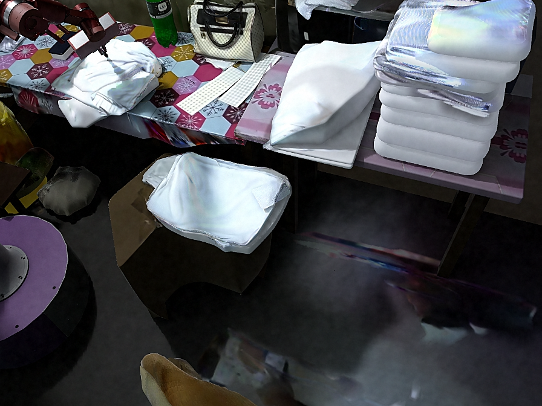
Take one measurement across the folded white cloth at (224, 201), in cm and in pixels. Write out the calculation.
Real size ≈ 37.8 cm
Edge pixels: (164, 184), (270, 215)
Size in the image = √((270 - 164)² + (215 - 184)²) = 110 px
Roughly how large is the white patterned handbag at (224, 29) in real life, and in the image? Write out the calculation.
Real size ≈ 28.7 cm
Edge pixels: (189, 26), (264, 33)
Size in the image = √((264 - 189)² + (33 - 26)²) = 75 px
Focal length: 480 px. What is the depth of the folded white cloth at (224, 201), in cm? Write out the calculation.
Depth = focal length × real size / size in the image = 480 × 37.8 / 110 = 164.9 cm
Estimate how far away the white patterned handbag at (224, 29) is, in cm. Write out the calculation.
Depth = focal length × real size / size in the image = 480 × 28.7 / 75 = 183.7 cm
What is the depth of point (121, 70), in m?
1.769
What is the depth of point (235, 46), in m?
1.799
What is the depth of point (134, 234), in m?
1.640
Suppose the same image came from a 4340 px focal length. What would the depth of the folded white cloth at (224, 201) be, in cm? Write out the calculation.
Depth = focal length × real size / size in the image = 4340 × 37.8 / 110 = 1491.4 cm
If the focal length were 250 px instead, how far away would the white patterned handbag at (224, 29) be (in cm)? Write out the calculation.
Depth = focal length × real size / size in the image = 250 × 28.7 / 75 = 95.7 cm
